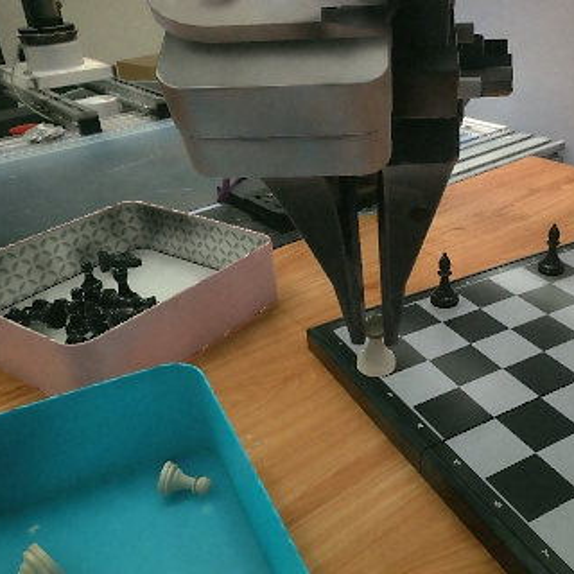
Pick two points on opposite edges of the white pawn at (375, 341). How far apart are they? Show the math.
True span: about 2.6 cm
Opposite edges: (375, 315), (375, 376)
Span in the image = 376 - 315 = 61 px
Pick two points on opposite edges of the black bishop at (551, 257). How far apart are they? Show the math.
True span: about 3.5 cm
Opposite edges: (551, 228), (551, 275)
Span in the image = 275 - 228 = 47 px
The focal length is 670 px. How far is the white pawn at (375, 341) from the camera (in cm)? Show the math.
Distance = focal length * true span / span in the image = 670 * 2.6 / 61 = 28.6 cm
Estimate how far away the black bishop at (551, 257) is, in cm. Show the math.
Distance = focal length * true span / span in the image = 670 * 3.5 / 47 = 49.9 cm
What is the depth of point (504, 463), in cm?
32.5
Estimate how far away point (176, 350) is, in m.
0.433
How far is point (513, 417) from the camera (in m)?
0.355
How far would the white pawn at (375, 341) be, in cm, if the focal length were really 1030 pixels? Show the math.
Distance = focal length * true span / span in the image = 1030 * 2.6 / 61 = 43.9 cm
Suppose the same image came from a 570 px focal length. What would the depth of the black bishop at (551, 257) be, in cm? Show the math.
Distance = focal length * true span / span in the image = 570 * 3.5 / 47 = 42.4 cm
